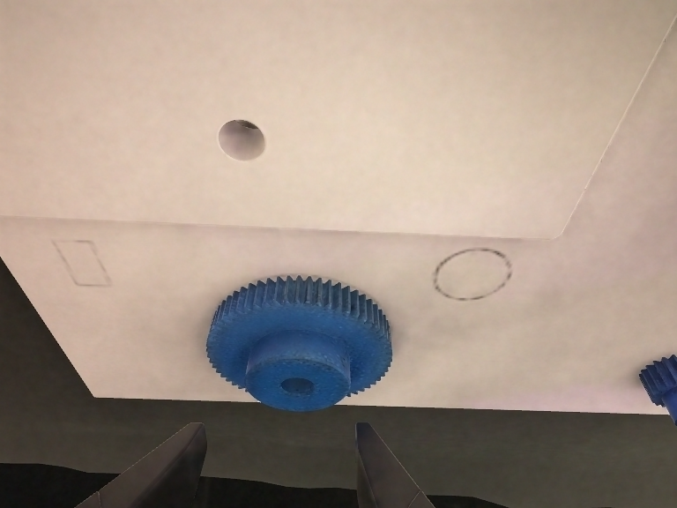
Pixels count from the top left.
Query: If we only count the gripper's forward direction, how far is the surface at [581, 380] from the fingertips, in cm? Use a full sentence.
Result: Along the tool axis, the surface at [581, 380] sits beyond the tool tip by 4.1cm.
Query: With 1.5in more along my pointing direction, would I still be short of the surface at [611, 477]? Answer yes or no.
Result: Yes
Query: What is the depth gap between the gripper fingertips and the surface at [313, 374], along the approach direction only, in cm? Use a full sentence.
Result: In the gripper's forward direction, the gap from the tips to the surface at [313, 374] measures 1.0cm.
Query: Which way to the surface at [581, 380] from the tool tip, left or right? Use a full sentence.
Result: With the gripper as reference, the surface at [581, 380] sits to the right.
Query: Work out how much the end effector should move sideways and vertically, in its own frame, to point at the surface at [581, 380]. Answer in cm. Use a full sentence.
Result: To line the gripper up with the surface at [581, 380] in its own frame, it should move 11.5cm to the right and 1.5cm down.
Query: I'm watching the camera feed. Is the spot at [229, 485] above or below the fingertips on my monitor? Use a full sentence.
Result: In the camera image, the spot at [229, 485] is below the fingertips.
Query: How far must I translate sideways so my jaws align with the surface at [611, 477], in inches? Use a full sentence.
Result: I need to move sideways to line up with the surface at [611, 477], and the move is 7.2in to the right.
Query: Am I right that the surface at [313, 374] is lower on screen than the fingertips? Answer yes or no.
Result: No.
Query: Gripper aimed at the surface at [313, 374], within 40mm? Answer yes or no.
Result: Yes
